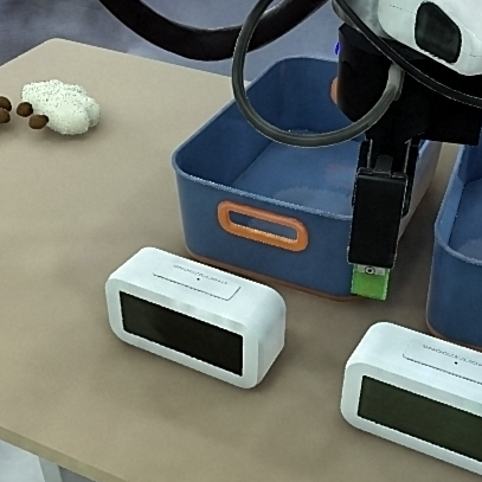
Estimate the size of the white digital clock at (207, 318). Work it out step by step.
Actual size ≈ 14.4 cm
Opposite edges: (107, 279), (282, 348)
Size in pixels = √((282 − 107)² + (348 − 279)²) = 188 px
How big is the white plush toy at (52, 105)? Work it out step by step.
Actual size ≈ 9.4 cm
Opposite edges: (21, 100), (100, 113)
Size in pixels = √((100 − 21)² + (113 − 100)²) = 80 px
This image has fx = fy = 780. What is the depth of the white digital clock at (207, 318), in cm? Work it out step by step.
Distance = focal length × actual size ÷ size in pixels = 780 × 14.4 ÷ 188 = 59.7 cm
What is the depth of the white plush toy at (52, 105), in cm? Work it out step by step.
Distance = focal length × actual size ÷ size in pixels = 780 × 9.4 ÷ 80 = 91.7 cm
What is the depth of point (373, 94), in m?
0.427
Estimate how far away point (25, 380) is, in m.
0.599
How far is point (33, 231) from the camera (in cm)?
75.0
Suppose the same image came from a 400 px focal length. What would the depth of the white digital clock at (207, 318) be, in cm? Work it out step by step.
Distance = focal length × actual size ÷ size in pixels = 400 × 14.4 ÷ 188 = 30.6 cm
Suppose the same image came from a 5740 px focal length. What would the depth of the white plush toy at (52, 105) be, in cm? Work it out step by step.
Distance = focal length × actual size ÷ size in pixels = 5740 × 9.4 ÷ 80 = 674.5 cm
